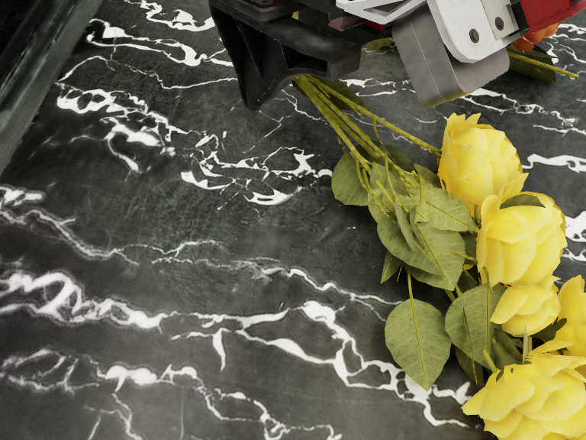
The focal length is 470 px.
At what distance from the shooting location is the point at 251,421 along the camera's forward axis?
0.267 metres

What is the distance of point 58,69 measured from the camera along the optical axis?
401mm

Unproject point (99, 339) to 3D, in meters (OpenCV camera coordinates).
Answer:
(-0.118, 0.073, 0.287)

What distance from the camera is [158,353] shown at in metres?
0.284

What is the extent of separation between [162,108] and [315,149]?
0.126m

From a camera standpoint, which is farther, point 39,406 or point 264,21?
point 39,406

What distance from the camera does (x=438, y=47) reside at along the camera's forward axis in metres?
0.194

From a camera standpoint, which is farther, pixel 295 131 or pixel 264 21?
pixel 295 131

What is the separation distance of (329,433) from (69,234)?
0.212 metres

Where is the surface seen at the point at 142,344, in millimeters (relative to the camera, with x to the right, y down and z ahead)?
(-92, 76, 286)

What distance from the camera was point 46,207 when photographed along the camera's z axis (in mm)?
329

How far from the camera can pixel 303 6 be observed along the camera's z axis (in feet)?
0.842

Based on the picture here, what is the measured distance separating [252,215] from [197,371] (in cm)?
10.9

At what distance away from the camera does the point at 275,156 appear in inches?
13.79

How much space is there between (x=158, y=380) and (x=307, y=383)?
0.088 metres

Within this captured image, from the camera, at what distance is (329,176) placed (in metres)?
0.342

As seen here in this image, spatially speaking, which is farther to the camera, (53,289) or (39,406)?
(53,289)
